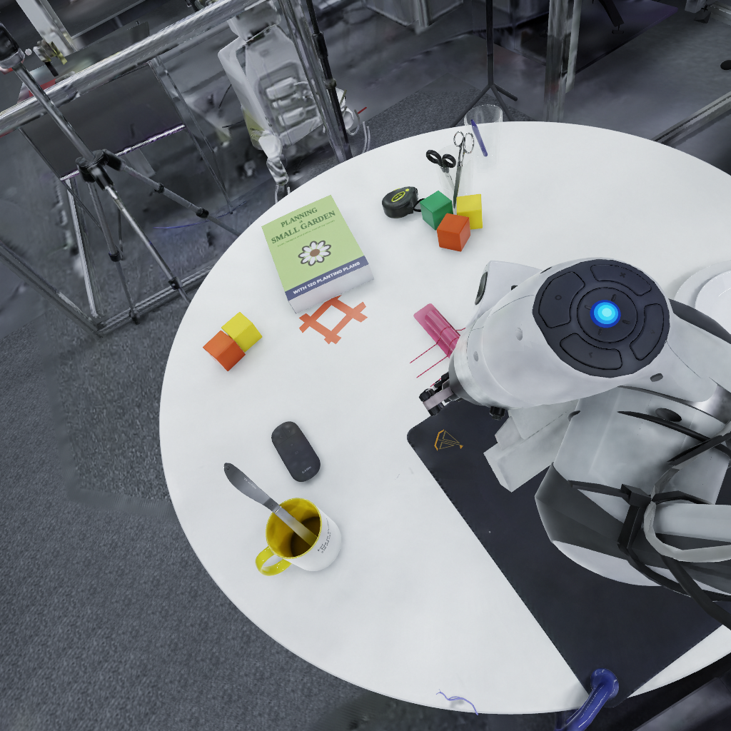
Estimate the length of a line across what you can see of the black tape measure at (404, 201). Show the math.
Actual span ≈ 8.4 cm
Endpoints: (382, 208), (418, 197)
Span in pixels = √((418 − 382)² + (208 − 197)²) = 38 px
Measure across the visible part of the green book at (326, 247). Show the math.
Actual span ≈ 17.6 cm
Endpoints: (277, 270), (353, 236)
Span in pixels = √((353 − 277)² + (270 − 236)²) = 83 px
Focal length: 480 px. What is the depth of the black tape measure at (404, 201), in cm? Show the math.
Depth = focal length × actual span / span in pixels = 480 × 8.4 / 38 = 106.1 cm
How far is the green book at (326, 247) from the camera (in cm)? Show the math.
Depth = focal length × actual span / span in pixels = 480 × 17.6 / 83 = 101.8 cm
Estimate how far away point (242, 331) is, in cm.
94.2
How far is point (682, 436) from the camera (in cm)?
28.7
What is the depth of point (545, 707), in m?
0.570
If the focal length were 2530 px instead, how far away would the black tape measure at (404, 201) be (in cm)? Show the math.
Depth = focal length × actual span / span in pixels = 2530 × 8.4 / 38 = 559.3 cm
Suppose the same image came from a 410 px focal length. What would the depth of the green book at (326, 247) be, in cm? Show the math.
Depth = focal length × actual span / span in pixels = 410 × 17.6 / 83 = 86.9 cm
